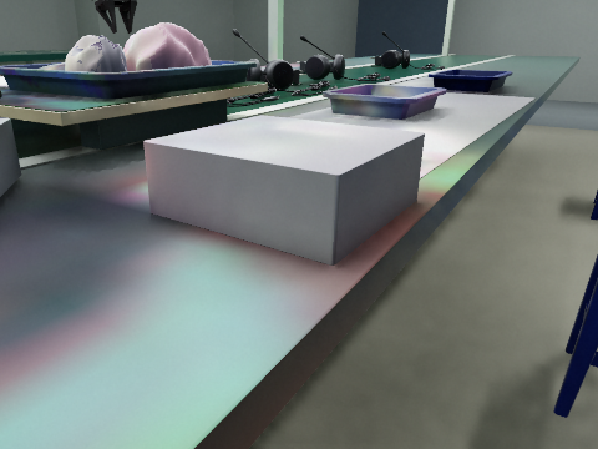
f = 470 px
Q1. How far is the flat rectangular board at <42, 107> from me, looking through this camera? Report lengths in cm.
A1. 50.6

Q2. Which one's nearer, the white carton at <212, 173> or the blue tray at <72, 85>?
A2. white carton

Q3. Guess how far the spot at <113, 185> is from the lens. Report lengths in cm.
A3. 45.4

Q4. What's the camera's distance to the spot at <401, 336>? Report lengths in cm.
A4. 146.6

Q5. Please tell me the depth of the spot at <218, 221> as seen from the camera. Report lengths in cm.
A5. 34.2

